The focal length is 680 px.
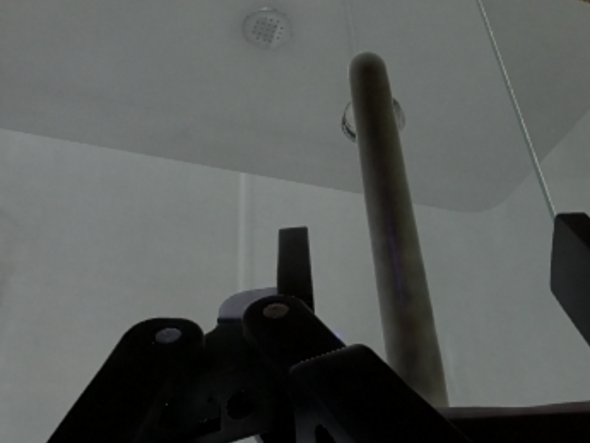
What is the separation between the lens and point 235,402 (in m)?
0.122

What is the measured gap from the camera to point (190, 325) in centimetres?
11.8

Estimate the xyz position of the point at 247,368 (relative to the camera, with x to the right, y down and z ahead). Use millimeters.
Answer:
(-8, 25, 117)

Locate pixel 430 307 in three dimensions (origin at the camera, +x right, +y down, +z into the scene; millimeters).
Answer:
(47, 30, 240)

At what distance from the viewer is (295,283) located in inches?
5.36

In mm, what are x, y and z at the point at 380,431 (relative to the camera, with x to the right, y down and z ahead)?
(11, 26, 86)

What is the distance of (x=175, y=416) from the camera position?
0.117m

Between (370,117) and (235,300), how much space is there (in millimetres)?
170

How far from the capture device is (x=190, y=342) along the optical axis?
0.371 feet

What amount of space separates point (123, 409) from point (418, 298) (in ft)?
0.508

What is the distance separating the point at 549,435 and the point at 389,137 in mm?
200

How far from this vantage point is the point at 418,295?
0.783 ft

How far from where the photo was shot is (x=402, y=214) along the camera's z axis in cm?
25.9

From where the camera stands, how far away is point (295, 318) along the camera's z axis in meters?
0.119

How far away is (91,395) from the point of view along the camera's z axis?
0.334ft
